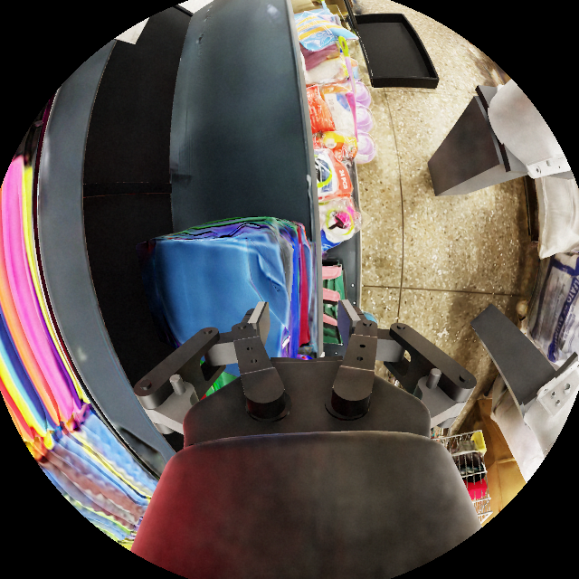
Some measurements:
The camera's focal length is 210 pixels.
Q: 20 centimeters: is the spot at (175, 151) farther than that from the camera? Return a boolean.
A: true
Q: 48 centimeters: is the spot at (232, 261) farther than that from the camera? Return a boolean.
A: false
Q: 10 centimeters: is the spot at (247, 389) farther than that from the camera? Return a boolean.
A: false
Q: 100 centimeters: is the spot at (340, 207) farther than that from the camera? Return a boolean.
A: false
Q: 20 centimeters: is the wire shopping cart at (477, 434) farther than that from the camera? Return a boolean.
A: true
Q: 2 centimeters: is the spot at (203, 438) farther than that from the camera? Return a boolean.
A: true
